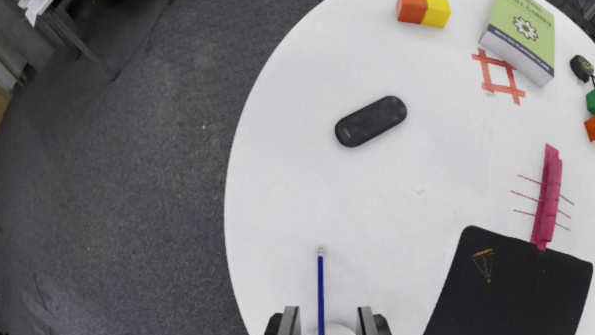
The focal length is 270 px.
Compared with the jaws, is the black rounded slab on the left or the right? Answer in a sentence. Pretty sure it's right.
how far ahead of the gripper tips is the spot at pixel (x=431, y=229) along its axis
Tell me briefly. 23.8 cm forward.
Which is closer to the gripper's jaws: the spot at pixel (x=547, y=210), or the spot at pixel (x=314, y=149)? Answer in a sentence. That would be the spot at pixel (x=314, y=149).
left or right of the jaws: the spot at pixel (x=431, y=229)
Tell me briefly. Right, as far as I can tell.
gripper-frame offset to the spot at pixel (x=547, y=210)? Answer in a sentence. Using the gripper's own axes, the move from the fingertips to the spot at pixel (x=547, y=210) is 37.0 cm right, 2.3 cm down and 22.3 cm forward.
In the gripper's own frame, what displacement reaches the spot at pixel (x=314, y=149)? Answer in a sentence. Go 2.3 cm left, 8.7 cm up and 27.3 cm forward.
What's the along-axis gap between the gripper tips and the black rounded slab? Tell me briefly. Roughly 27.6 cm ahead of the tips.
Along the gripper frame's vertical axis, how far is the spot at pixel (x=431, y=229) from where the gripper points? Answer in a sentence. The up/down move of the end effector in its own frame that lines it up with the spot at pixel (x=431, y=229) is 3.0 cm down.
